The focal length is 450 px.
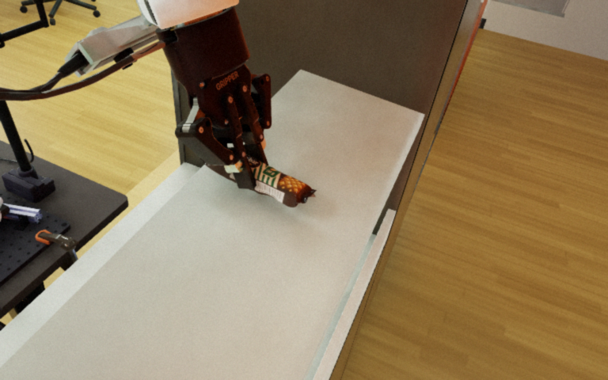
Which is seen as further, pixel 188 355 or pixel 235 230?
pixel 235 230

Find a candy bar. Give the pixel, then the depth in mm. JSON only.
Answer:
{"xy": [264, 173], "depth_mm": 478}

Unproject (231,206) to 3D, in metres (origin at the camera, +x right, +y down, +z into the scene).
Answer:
(-0.078, 0.018, 0.491)

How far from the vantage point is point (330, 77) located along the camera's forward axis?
96.1 centimetres

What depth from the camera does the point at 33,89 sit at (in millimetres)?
349

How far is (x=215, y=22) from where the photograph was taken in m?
0.39

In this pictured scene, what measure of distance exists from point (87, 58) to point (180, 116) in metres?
0.83

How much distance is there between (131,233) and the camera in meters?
1.10

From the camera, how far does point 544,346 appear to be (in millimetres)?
1969

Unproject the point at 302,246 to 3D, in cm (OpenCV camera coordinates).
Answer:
(-0.1, 5.8, 46.6)

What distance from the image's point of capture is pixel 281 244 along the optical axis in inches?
18.26

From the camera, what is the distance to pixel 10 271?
0.98 meters

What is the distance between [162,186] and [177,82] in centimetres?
28.4

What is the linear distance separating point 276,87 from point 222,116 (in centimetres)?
62.2

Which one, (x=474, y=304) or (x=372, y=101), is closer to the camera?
(x=372, y=101)

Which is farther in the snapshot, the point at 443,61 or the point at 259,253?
the point at 443,61

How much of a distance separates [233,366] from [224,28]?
11.18 inches

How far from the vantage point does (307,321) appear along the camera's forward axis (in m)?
0.41
